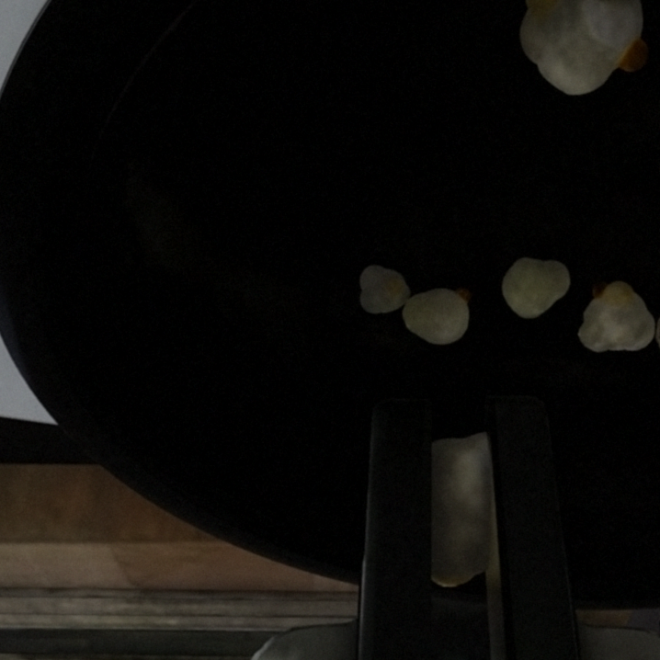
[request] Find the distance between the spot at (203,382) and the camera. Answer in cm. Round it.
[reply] Roughly 17 centimetres.
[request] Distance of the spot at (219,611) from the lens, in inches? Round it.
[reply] The spot at (219,611) sits about 14 inches away.
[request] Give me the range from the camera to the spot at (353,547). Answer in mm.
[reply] 187 millimetres.
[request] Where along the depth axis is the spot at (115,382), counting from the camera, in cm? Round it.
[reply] Estimated at 15 centimetres.
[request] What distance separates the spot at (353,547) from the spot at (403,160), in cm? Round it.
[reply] Roughly 7 centimetres in a straight line.
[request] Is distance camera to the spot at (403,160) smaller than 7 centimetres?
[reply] no
